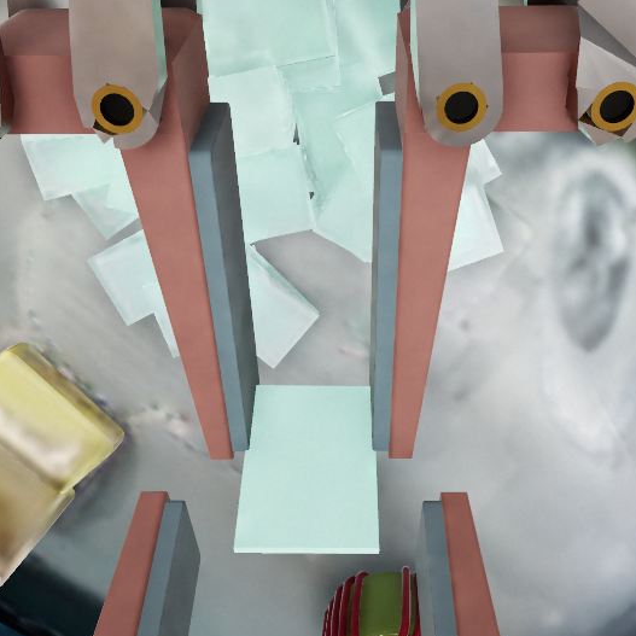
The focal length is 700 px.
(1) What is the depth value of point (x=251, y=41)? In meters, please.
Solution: roughly 0.191 meters
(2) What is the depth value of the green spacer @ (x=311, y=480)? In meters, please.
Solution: roughly 0.123 meters
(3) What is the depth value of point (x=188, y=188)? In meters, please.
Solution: roughly 0.095 meters
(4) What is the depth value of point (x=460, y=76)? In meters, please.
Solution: roughly 0.079 meters
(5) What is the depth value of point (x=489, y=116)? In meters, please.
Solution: roughly 0.082 meters
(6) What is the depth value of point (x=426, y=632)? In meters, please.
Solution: roughly 0.108 meters
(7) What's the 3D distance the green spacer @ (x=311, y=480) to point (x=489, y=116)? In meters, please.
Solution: roughly 0.070 meters
